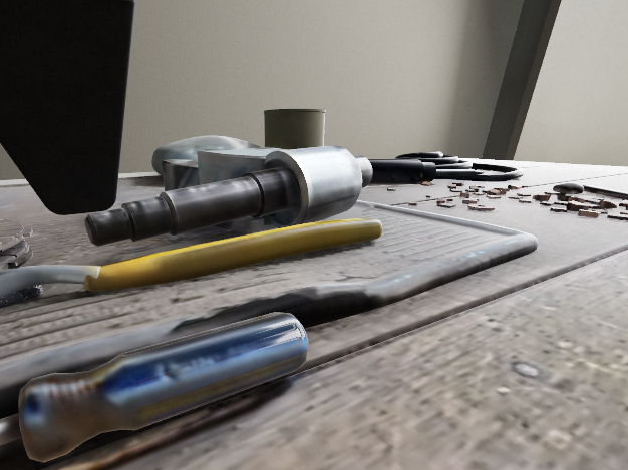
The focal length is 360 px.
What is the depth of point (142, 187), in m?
0.381
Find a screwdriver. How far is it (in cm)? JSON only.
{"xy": [221, 371], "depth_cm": 7.2}
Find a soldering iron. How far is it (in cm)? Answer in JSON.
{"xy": [414, 168], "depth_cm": 40.2}
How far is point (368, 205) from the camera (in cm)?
26.1
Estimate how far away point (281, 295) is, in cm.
10.7
